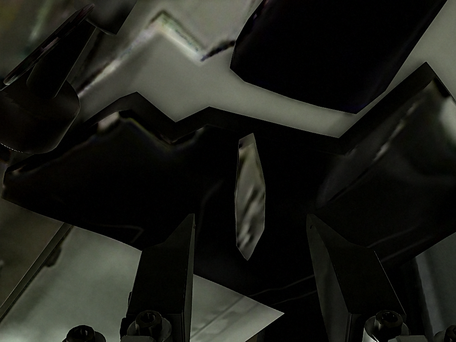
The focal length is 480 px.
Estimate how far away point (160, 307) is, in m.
0.106
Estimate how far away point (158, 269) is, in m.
0.119
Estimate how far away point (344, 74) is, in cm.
16.1
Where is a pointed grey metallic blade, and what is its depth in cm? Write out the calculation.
Location: (244, 190)
Edges: (234, 196), (265, 196)
Apparent span = 265 - 234 = 31 px
Actual span ≈ 1.2 cm
Distance from the camera = focal length * actual span / apparent span = 480 * 1.2 / 31 = 18.6 cm
